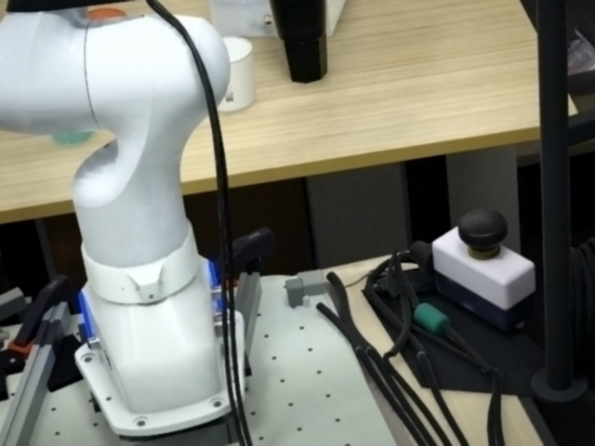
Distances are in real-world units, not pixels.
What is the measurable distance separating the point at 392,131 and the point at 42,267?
63.9 centimetres

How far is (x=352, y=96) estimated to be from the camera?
80.31 inches

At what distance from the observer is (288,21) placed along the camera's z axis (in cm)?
202.1

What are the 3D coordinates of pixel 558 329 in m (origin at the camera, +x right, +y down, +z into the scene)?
(0.265, 0.108, 1.619)

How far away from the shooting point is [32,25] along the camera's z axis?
1.50 m

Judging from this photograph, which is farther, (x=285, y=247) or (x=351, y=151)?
(x=285, y=247)

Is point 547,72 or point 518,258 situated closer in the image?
point 547,72

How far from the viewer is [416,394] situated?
167.9 cm

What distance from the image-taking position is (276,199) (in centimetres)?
287.5

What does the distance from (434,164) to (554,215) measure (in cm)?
76.7

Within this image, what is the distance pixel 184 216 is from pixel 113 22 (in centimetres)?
22.9

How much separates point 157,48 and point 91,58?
0.209ft

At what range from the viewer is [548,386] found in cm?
167.1

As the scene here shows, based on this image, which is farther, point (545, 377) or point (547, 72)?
point (545, 377)

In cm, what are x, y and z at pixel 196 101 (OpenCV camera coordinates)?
(-9.6, -11.6, 151.5)

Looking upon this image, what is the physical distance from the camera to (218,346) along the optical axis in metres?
1.67

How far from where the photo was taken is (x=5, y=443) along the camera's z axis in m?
1.65

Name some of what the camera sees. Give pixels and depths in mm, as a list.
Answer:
- emergency stop button (477, 274): 1729 mm
- black cup (291, 15): 2013 mm
